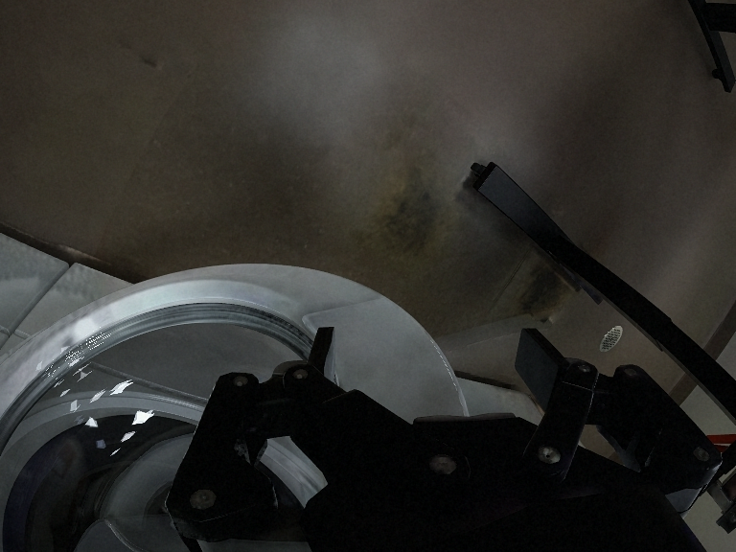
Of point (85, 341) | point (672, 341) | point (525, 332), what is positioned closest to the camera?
point (525, 332)

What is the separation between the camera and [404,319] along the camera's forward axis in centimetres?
25.9

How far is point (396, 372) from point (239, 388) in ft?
0.424

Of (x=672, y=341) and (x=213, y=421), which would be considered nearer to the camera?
(x=213, y=421)

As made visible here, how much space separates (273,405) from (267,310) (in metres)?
0.249

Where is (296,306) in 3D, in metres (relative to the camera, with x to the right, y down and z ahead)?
(-0.063, 0.027, 0.316)

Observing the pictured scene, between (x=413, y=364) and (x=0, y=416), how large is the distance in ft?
1.461

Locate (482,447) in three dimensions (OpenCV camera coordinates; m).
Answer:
(0.029, 0.043, 0.081)

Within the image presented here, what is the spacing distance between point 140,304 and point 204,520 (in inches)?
15.59

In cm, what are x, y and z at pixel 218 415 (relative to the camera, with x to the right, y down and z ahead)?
(-4.0, 3.7, 8.7)

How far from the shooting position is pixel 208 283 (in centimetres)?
36.9

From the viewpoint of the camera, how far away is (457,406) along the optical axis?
7.33 inches

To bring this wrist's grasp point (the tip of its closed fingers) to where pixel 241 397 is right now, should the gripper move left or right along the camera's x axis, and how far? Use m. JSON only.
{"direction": "left", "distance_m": 0.063}

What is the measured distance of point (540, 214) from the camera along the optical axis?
76.0 cm

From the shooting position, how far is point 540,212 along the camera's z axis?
757 mm

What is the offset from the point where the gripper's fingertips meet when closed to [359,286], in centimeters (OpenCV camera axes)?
(-3.4, -2.0, 14.2)

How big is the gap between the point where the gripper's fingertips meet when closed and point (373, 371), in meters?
0.061

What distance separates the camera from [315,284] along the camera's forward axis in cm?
32.7

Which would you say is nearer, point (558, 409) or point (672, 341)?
point (558, 409)

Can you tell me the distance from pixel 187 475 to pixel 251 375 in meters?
0.045

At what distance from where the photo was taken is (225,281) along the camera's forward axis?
1.192 ft

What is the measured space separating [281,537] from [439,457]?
0.124ft

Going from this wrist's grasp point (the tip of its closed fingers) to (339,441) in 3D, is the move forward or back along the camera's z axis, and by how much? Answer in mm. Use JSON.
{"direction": "back", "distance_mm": 79}

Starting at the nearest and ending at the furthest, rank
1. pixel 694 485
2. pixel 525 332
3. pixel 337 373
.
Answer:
pixel 694 485
pixel 525 332
pixel 337 373

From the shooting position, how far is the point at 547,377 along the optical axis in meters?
0.126

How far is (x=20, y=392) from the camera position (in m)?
0.264

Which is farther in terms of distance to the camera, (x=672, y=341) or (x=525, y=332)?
(x=672, y=341)
